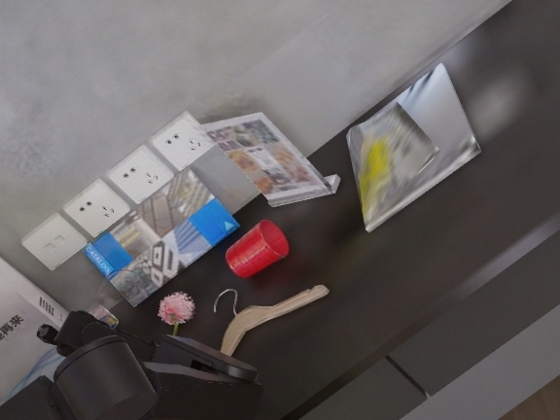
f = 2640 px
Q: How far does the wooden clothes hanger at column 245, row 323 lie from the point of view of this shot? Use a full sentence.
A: The camera is separated from the wooden clothes hanger at column 245, row 323 by 4.51 m.
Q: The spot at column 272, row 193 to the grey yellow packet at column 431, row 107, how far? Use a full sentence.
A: The actual distance between the spot at column 272, row 193 and the grey yellow packet at column 431, row 107 is close to 0.33 m.
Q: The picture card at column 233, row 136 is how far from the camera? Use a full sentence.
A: The picture card at column 233, row 136 lies at roughly 4.58 m from the camera.
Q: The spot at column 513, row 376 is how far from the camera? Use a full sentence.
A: Along the camera's viewing axis, the spot at column 513, row 376 is 5.10 m out.
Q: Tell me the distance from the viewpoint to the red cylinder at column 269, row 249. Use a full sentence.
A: From the lens, the red cylinder at column 269, row 249 is about 4.54 m away.
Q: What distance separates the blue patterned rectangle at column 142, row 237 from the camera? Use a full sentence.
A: The blue patterned rectangle at column 142, row 237 sits 4.74 m from the camera.
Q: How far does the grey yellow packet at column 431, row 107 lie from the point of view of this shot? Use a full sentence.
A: The image puts the grey yellow packet at column 431, row 107 at a depth of 4.56 m.
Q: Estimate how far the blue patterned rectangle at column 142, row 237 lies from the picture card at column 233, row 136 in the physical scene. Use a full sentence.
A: The distance separating the picture card at column 233, row 136 and the blue patterned rectangle at column 142, row 237 is roughly 0.29 m.
